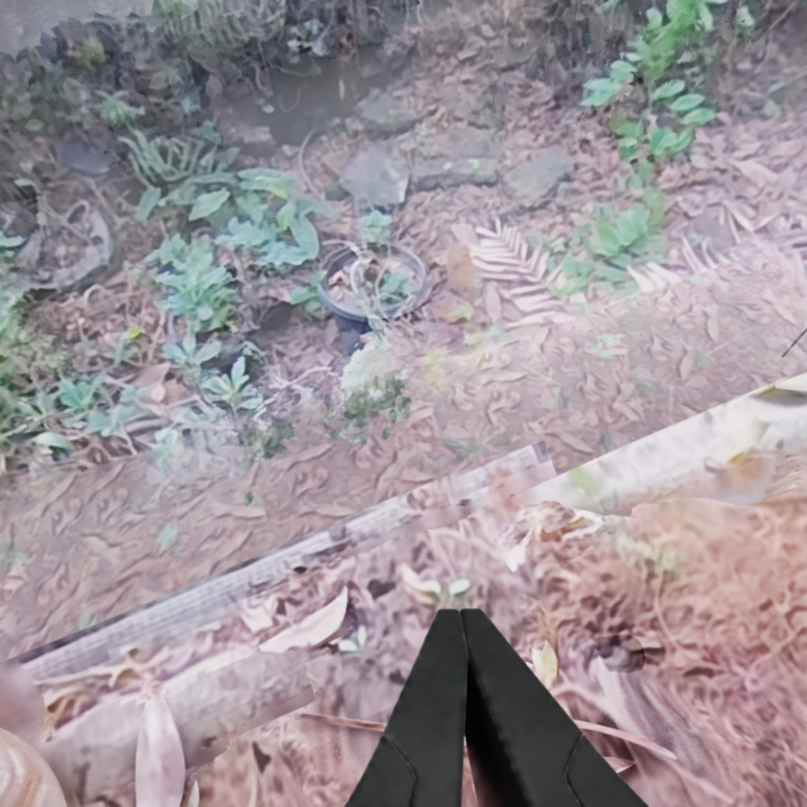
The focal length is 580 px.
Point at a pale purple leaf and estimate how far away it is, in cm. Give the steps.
Pixel: (154, 791)
Edges: (136, 749), (182, 749)
Apparent size = 182 − 136 = 46 px
True size ≈ 2.5 cm
Depth = focal length × true size ÷ apparent size = 580 × 2.5 ÷ 46 = 31.5 cm
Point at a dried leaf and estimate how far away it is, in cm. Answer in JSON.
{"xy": [547, 662], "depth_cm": 29.9}
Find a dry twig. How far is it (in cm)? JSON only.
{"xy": [304, 718], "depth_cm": 29.8}
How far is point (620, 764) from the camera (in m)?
0.241
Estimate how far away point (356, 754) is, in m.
0.270
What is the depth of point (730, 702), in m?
0.284
